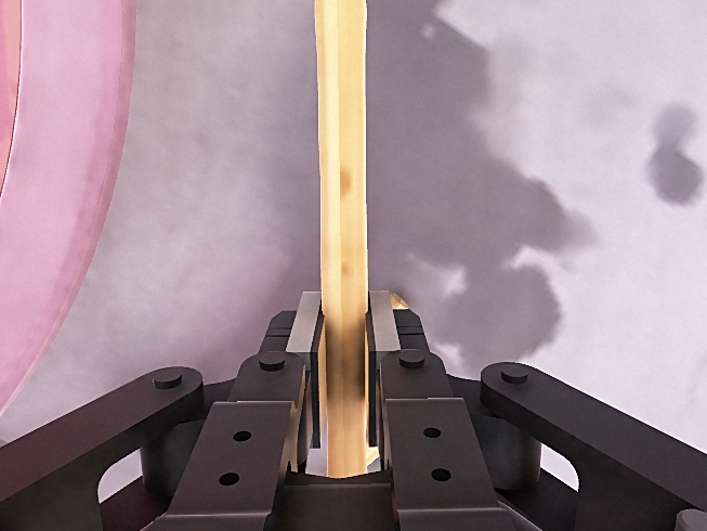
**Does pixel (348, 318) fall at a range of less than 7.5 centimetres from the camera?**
Nope.

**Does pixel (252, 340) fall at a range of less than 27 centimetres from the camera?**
Nope.

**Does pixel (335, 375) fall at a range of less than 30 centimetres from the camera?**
Yep.

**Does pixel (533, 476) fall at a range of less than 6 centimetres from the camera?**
Nope.

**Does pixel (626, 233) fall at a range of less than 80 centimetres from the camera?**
Yep.

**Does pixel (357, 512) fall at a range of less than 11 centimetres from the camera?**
Yep.

